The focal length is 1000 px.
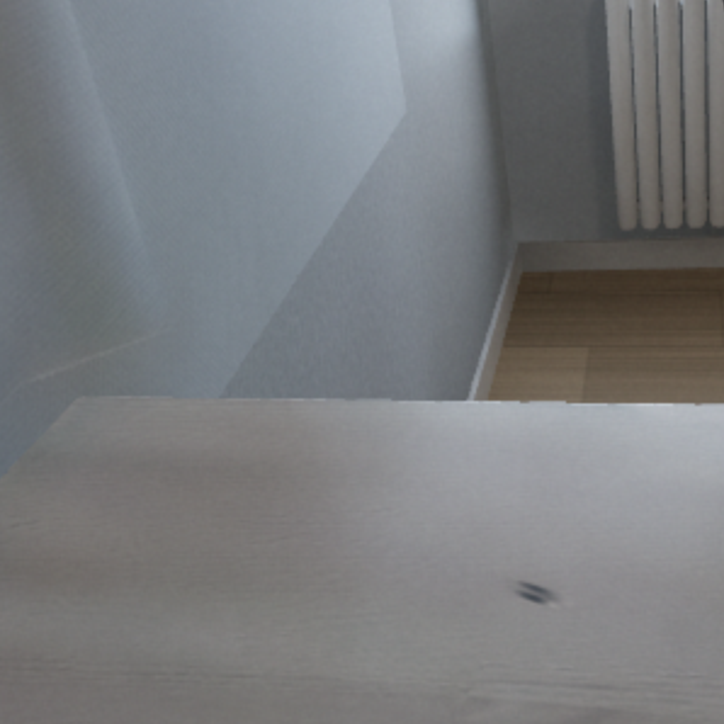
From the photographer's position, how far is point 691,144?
1720 millimetres

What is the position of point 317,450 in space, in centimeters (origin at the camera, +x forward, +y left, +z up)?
(43.8, 1.9, -3.8)

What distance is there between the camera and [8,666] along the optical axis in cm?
36.6

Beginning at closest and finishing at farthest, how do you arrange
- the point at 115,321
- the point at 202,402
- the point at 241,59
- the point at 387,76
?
the point at 202,402, the point at 115,321, the point at 241,59, the point at 387,76

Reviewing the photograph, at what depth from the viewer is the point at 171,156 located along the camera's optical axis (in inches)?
27.19

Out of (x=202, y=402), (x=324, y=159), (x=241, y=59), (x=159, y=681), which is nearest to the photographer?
(x=159, y=681)

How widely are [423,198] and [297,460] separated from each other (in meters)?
0.950

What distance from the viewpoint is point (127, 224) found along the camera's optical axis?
0.640 m

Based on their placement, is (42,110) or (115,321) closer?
(42,110)

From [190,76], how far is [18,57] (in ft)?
0.640

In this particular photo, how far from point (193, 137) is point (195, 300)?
0.118 meters

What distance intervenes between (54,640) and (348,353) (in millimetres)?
692

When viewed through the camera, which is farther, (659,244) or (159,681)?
(659,244)

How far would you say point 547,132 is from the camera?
6.173 ft

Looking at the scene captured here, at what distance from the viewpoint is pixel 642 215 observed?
5.984 ft

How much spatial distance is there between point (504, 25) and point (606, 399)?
28.04 inches

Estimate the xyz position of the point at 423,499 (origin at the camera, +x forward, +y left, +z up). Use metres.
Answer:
(0.399, -0.025, -0.054)

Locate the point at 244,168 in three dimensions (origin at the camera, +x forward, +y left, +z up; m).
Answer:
(0.802, 0.095, 0.156)

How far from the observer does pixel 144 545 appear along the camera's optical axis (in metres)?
0.407

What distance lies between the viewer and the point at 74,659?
36.3 centimetres

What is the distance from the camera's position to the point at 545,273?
203.7 centimetres

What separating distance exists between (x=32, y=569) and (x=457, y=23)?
4.320 feet

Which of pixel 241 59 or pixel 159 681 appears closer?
pixel 159 681
